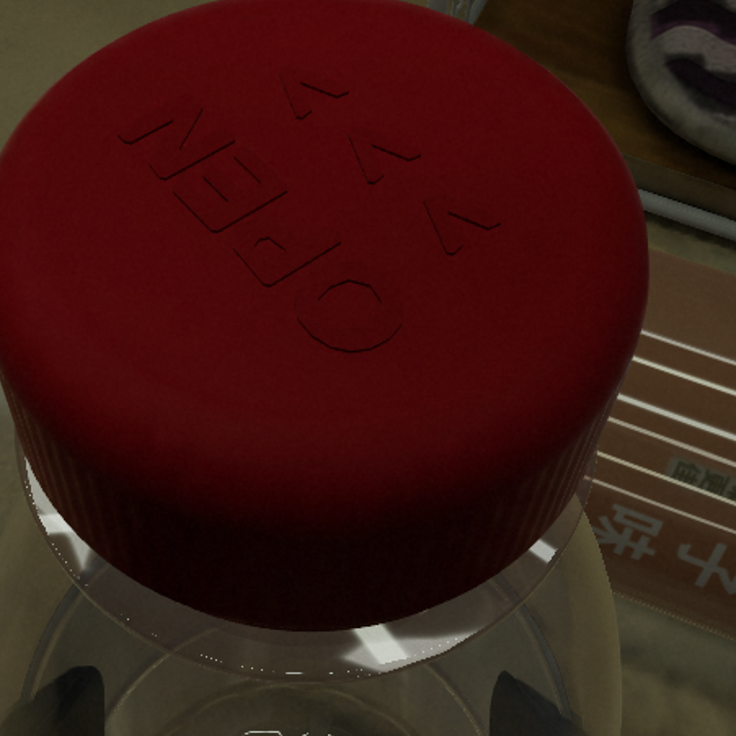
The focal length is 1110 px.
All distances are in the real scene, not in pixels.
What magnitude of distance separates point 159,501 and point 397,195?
18 millimetres

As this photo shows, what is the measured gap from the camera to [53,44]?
0.299 m

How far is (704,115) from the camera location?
25.8cm

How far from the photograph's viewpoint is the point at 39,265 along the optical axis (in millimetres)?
47

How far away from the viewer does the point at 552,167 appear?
0.052m

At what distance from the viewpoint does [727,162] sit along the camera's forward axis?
0.885 ft

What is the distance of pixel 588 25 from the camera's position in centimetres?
29.1

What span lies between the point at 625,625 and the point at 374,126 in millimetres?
191

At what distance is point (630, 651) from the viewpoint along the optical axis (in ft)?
0.732

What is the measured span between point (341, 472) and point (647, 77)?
243 mm

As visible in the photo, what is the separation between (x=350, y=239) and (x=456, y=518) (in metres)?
0.013

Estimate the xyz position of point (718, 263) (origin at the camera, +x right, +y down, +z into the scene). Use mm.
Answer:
(84, -25, 274)

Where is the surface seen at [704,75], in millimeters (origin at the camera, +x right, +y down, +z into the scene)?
(76, -66, 260)

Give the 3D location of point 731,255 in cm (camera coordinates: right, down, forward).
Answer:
(8.8, -2.7, 27.6)

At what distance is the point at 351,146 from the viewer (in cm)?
5.2

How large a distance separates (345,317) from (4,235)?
0.051 ft

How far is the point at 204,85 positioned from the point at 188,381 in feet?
0.056

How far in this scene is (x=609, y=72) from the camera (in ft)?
0.927
